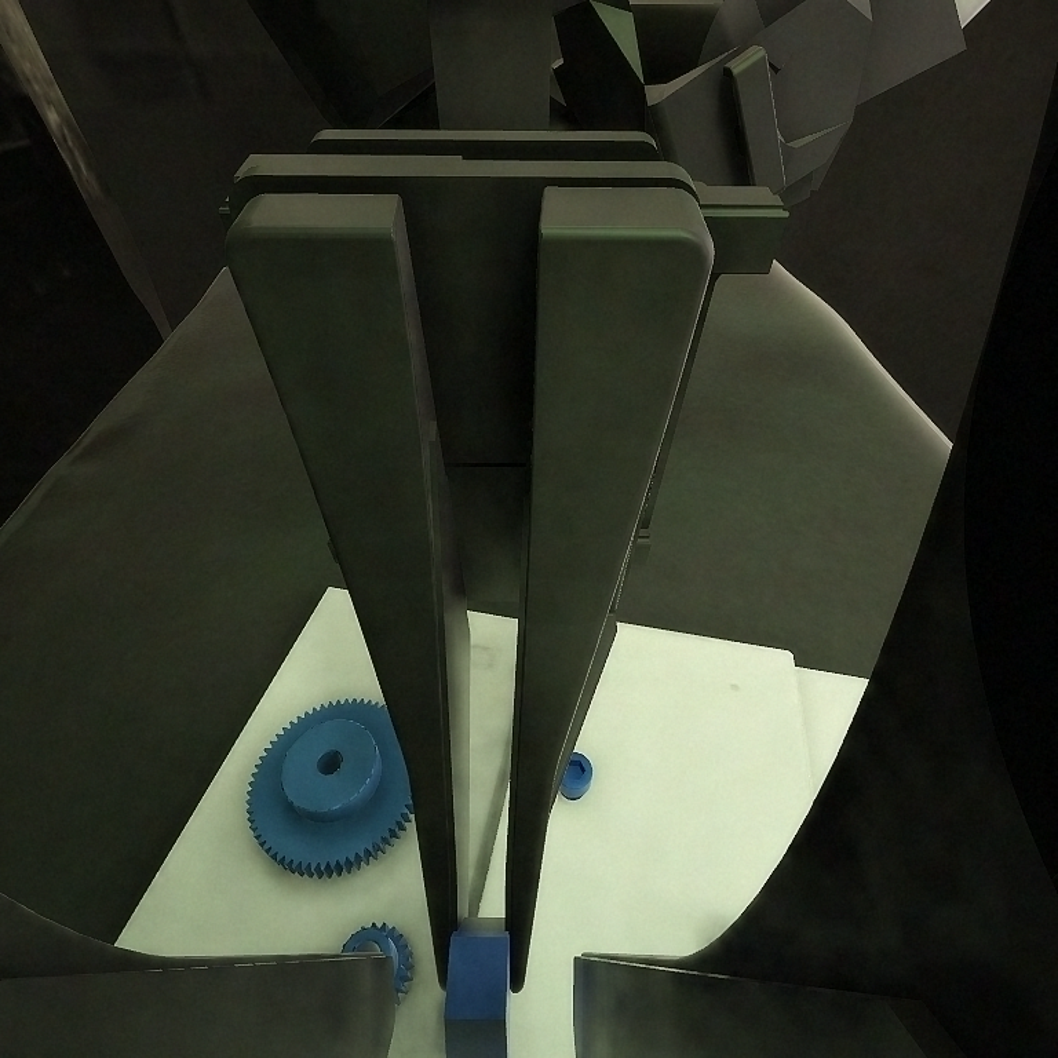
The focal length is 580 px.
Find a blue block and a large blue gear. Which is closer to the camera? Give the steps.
Blue block: at (481, 956), depth: about 8.7 cm
Large blue gear: at (296, 794), depth: about 19.7 cm
Comparison: 8.7 < 19.7
Closer to the camera: blue block
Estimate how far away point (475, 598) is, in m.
0.150
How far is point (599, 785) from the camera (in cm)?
20.6
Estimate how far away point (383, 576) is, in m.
0.087
